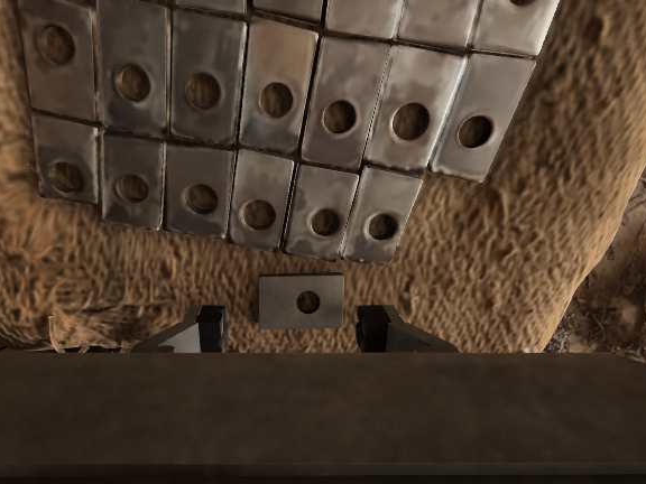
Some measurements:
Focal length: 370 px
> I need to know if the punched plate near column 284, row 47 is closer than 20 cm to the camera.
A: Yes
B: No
A
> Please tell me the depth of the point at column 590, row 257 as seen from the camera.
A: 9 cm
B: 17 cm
B
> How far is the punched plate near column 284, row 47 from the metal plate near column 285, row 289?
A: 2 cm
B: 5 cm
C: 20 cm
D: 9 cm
D
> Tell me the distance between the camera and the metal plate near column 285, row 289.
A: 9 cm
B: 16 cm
B
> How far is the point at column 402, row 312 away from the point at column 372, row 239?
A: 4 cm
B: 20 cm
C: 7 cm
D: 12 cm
A
